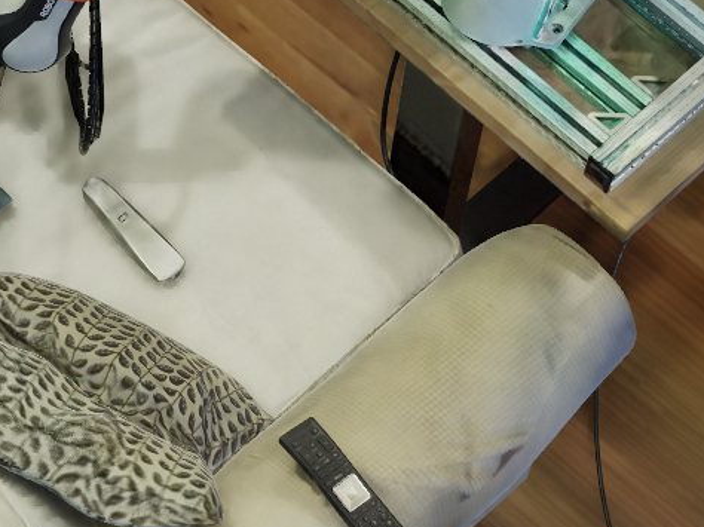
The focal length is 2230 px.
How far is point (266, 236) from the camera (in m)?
2.77
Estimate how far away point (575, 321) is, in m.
2.58
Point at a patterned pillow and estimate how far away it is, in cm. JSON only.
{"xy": [55, 420], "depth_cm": 237.3}
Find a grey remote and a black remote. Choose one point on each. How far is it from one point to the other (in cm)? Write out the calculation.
Grey remote: at (143, 241), depth ≈ 273.6 cm
Black remote: at (348, 481), depth ≈ 239.8 cm
Difference in the image plane ≈ 37.5 cm
Depth difference = 273.6 - 239.8 = 33.8 cm
Straight-line distance = √(difference in the image plane² + depth difference²) = √(37.5² + 33.8²) = 50.5 cm
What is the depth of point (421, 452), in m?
2.46
